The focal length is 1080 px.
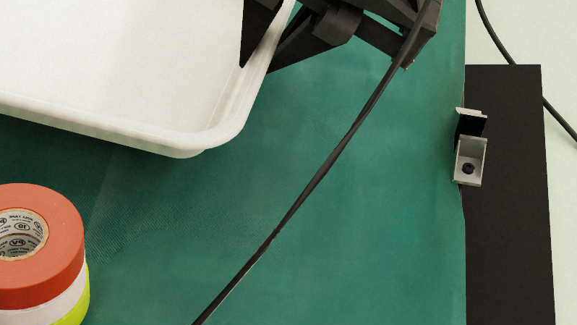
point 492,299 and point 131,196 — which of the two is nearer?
point 131,196

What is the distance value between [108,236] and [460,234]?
226mm

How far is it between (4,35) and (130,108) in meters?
0.109

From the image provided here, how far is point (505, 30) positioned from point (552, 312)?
34.7cm

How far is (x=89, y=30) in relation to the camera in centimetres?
74.2

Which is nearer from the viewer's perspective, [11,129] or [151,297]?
[151,297]

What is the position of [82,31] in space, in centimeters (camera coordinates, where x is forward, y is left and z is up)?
(74.1, 14.1, 9.0)

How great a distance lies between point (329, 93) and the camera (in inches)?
30.97

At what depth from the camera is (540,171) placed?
838 mm

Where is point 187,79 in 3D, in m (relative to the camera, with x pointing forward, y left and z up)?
(0.718, 0.067, 0.055)

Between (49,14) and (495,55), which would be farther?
(495,55)

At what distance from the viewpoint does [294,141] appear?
0.748m

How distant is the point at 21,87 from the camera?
0.699m

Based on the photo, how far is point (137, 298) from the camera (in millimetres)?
644

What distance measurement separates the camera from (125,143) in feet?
2.203

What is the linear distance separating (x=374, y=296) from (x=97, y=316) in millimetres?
167

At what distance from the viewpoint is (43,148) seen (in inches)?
28.34
